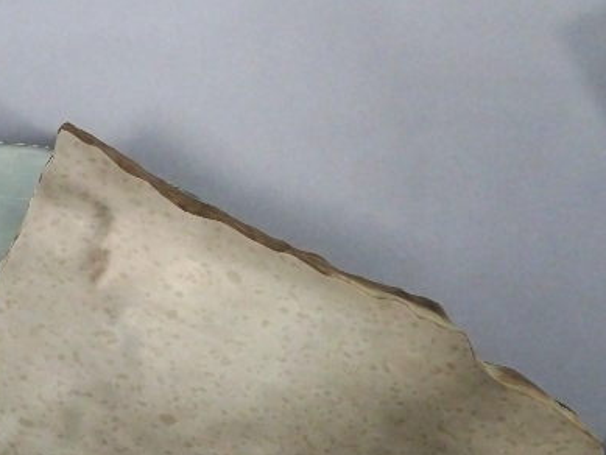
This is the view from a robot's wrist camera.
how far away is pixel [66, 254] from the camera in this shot Estimated at 16.3 cm.
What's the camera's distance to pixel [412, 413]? Around 17.6 cm.
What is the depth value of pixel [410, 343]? 17.3 cm.
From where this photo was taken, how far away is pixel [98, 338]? Close to 16.7 cm.
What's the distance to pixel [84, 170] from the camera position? Roughly 16.1 cm from the viewpoint.
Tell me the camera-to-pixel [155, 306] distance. The camera is 16.7 cm from pixel [155, 306].
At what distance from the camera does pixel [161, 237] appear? Maybe 16.5 cm.
